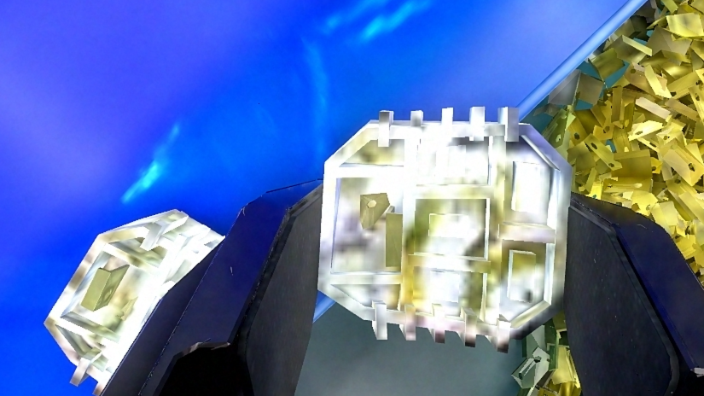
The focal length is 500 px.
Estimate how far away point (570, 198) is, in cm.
9.3
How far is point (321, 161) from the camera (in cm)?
12.4
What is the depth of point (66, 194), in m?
0.12
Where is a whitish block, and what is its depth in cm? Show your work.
Position in the image: (496, 252)
Endpoints: (321, 217), (567, 234)
Apparent size = √((567 - 321)² + (234 - 217)²) = 247 px
True size ≈ 4.5 cm
Depth = focal length × true size / apparent size = 500 × 4.5 / 247 = 9.1 cm
